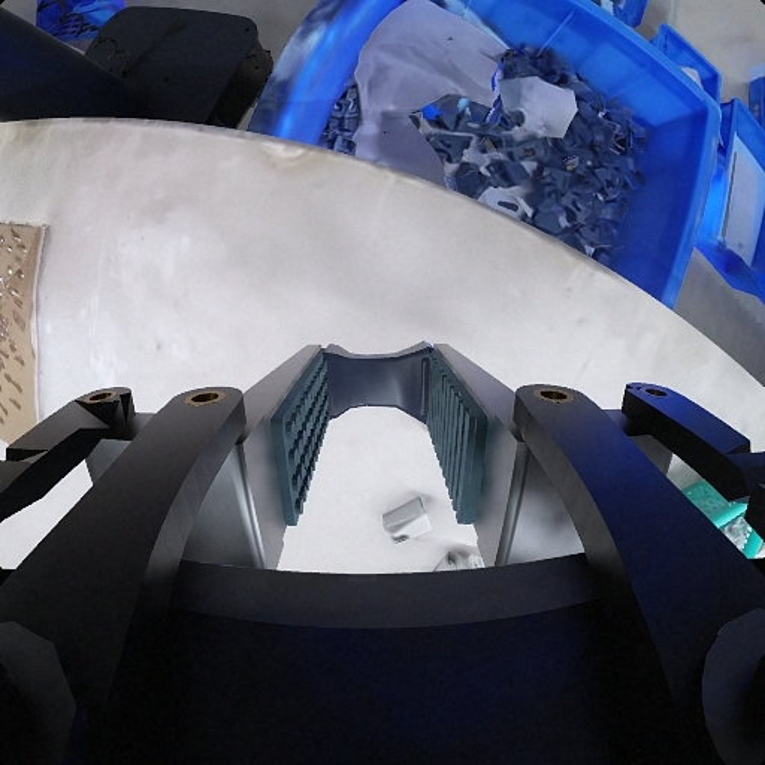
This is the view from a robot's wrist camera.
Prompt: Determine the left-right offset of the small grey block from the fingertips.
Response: Approximately 0.012 m to the right.

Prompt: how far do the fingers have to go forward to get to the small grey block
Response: About 0.030 m along the axis.

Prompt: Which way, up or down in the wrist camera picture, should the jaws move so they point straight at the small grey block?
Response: Move the hand down.

